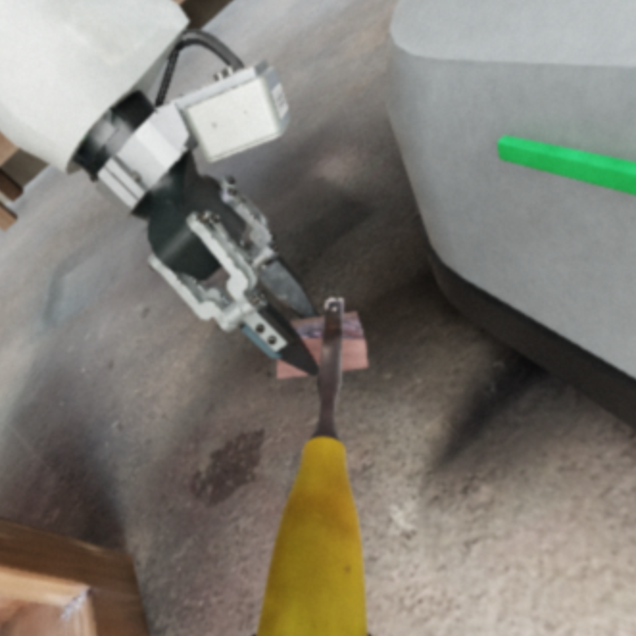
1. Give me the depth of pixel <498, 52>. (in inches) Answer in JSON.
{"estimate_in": 8.2}
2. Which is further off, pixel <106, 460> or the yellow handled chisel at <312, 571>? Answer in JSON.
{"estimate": "pixel <106, 460>"}
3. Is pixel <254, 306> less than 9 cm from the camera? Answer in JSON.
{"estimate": false}
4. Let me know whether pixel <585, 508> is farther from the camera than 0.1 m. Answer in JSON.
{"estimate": true}
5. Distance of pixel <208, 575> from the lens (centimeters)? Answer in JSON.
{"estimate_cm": 35.2}
